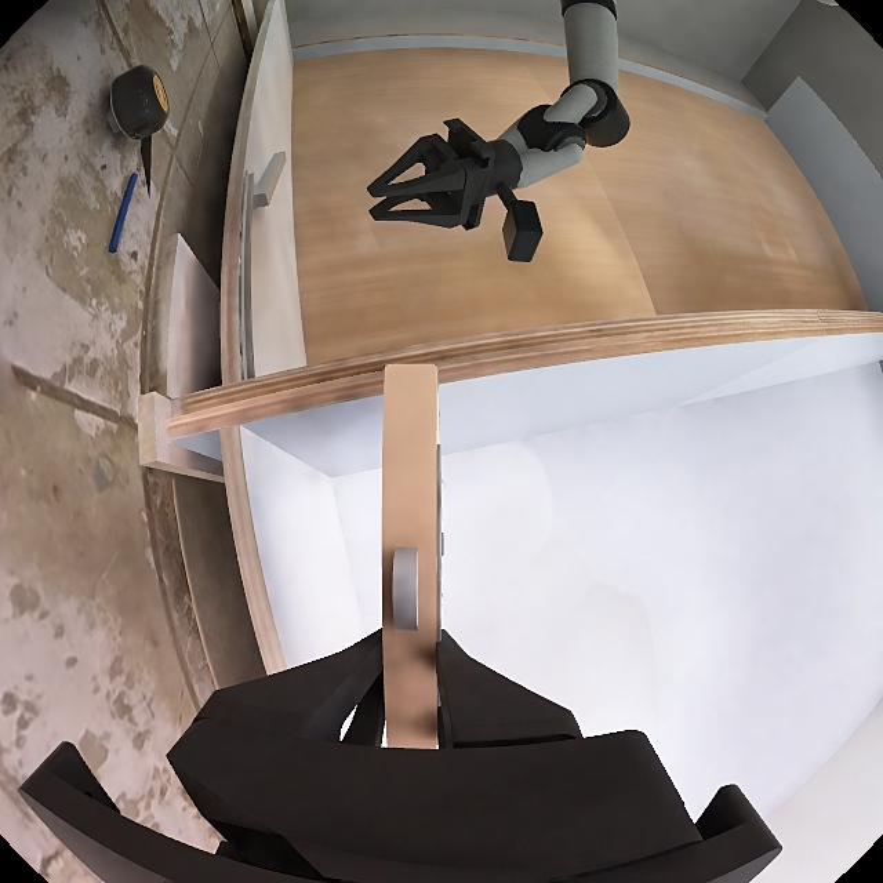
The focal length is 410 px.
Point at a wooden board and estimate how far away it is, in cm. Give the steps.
Position in the image: (415, 511)
Opposite edges: (381, 556), (444, 556)
Span in the image = 444 - 381 = 63 px
Actual span ~ 1.7 cm
Distance from the camera = focal length * actual span / span in the image = 410 * 1.7 / 63 = 11.1 cm
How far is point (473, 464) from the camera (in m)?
0.68
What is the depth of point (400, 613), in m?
0.10
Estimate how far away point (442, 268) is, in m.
0.67
